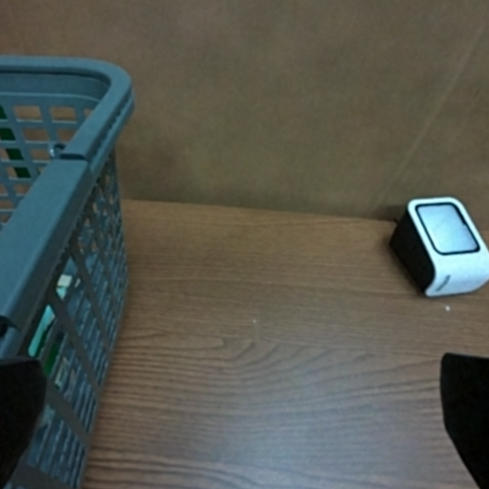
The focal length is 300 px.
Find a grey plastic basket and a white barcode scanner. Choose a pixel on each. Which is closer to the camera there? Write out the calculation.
Grey plastic basket: at (26, 265), depth ≈ 10.9 cm
White barcode scanner: at (435, 246), depth ≈ 40.7 cm
Compare the depths: 10.9 < 40.7
Closer: grey plastic basket
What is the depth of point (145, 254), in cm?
46.9
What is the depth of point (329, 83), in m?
0.406
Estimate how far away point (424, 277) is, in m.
0.415
